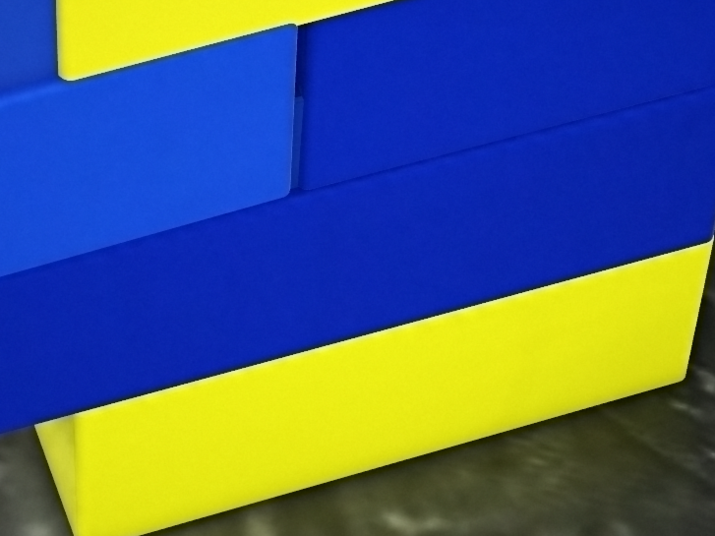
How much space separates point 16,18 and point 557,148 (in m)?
0.093

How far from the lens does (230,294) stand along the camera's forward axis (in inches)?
21.50

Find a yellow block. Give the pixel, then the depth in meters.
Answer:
(327, 405), 0.579 meters

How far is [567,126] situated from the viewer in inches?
21.32

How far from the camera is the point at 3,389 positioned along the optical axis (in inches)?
21.50

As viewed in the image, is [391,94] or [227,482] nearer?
[391,94]

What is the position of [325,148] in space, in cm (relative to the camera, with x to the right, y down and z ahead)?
(-0.4, -1.6, 52.7)

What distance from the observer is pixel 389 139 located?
530 mm

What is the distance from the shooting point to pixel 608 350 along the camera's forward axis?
0.594m

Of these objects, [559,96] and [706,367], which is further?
[706,367]

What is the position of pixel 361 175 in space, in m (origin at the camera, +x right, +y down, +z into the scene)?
(0.001, -0.012, 0.535)

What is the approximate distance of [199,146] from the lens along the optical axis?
51.5 cm

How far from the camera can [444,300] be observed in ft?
1.858

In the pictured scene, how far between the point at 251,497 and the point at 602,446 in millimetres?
53

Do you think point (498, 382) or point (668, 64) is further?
point (498, 382)

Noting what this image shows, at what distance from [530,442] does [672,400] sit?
2.3cm

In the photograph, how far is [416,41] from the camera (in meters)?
0.514
